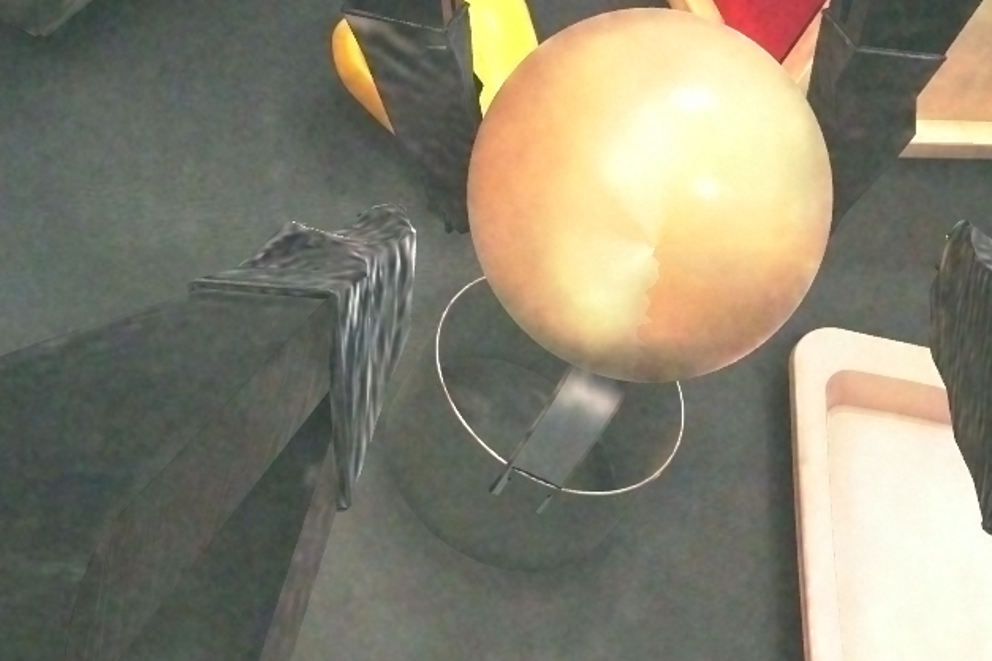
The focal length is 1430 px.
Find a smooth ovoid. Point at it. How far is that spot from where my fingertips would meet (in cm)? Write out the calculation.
Where the fingertips would meet: pixel (677, 243), depth: about 14.9 cm
Smooth ovoid: pixel (652, 127), depth: about 14.3 cm
Forward = object depth - fingertip depth = 14.3 - 14.9 = -0.6 cm
Right of the fingertips: about -0.3 cm
Down from the fingertips: about -1.2 cm
Straight-line distance = sqrt(forward^2 + right^2 + down^2) = sqrt((-0.6)^2 + (-0.3)^2 + (-1.2)^2) = 1.4 cm
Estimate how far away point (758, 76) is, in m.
0.152
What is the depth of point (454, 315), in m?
0.310
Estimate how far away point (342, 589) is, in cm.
28.4
